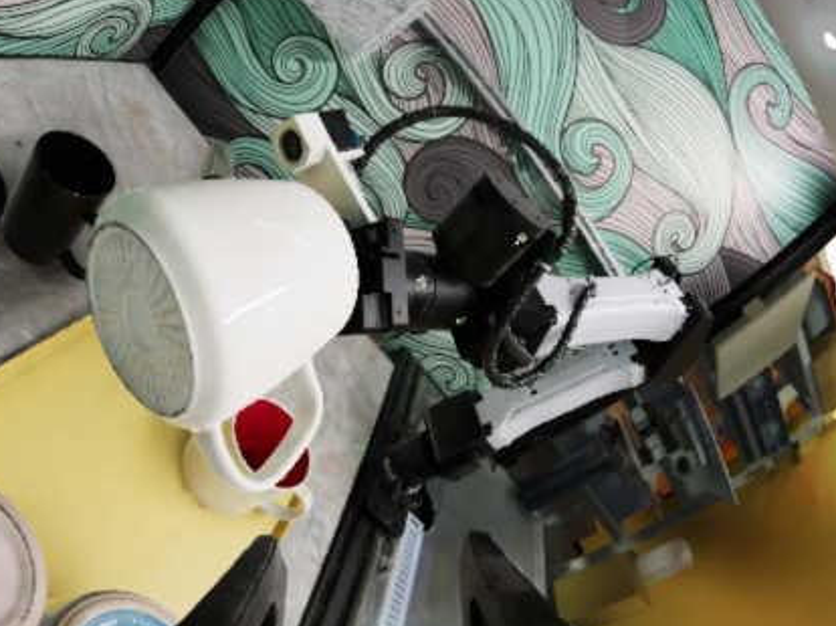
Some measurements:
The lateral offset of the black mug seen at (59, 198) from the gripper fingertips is 10 in to the left.
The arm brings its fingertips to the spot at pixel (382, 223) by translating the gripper 0 in to the right, 1 in up and 8 in forward.
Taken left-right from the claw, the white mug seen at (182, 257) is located 2 in to the left.
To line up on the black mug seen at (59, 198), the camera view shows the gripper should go up.
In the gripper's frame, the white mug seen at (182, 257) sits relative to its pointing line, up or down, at 2 in up.
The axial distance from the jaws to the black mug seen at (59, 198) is 10 in.
